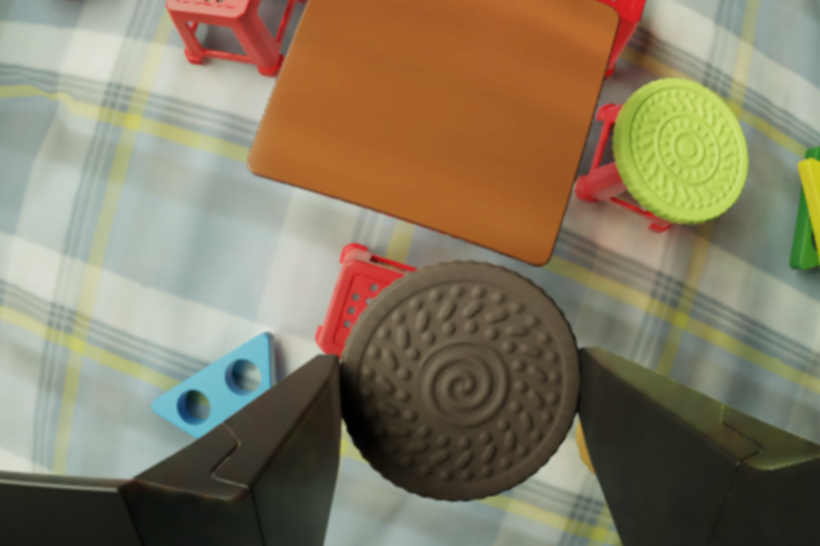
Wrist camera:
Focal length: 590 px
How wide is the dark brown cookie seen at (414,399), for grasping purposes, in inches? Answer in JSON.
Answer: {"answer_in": 1.7}
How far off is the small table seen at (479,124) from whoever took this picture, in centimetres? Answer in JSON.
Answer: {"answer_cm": 12.6}
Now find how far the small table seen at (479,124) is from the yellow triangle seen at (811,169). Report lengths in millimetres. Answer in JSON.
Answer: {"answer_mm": 152}
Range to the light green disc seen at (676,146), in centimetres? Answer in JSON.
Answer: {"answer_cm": 14.8}
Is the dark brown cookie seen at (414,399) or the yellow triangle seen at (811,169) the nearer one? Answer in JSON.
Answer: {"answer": "dark brown cookie"}
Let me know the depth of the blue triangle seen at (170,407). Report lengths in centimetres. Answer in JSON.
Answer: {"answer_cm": 20.1}
